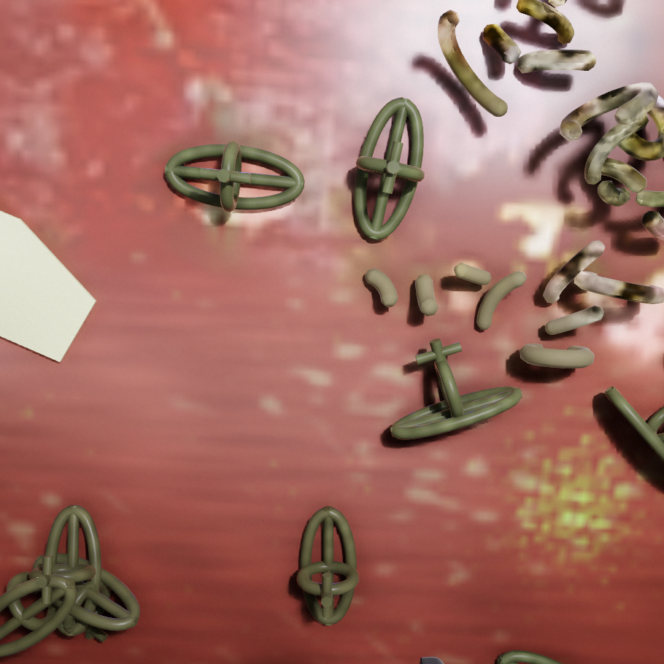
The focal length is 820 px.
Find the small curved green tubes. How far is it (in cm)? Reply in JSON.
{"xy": [635, 120], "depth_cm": 15.0}
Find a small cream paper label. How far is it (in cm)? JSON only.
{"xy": [1, 285], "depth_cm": 18.3}
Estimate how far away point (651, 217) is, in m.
0.165
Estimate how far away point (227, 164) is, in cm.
16.5
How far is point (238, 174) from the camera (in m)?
0.163
